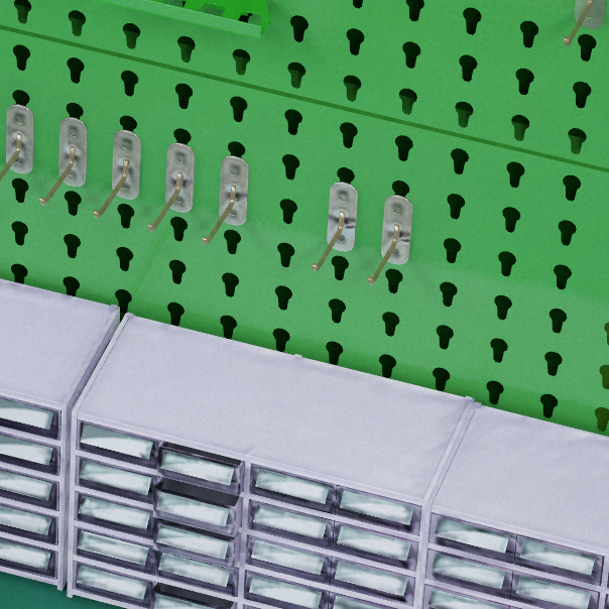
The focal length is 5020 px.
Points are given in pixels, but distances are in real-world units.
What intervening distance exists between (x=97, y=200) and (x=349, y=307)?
0.801ft

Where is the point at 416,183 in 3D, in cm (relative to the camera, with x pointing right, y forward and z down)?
(9.7, 434.1, -10.5)

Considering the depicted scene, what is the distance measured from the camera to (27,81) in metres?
4.408

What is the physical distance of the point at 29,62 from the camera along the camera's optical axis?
4.393 m

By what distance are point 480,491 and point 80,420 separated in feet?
1.185

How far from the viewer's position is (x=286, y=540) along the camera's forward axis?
4435 millimetres

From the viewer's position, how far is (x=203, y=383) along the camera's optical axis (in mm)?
4457

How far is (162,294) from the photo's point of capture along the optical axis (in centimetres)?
451.6

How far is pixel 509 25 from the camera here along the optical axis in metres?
4.206

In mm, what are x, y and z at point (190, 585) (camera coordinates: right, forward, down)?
(-103, 4505, 252)

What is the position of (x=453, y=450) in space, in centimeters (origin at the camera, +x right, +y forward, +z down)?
(13.1, 440.4, 12.8)

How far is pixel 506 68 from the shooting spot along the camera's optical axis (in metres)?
4.234

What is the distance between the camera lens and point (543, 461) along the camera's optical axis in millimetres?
4400

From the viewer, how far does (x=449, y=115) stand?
168.72 inches
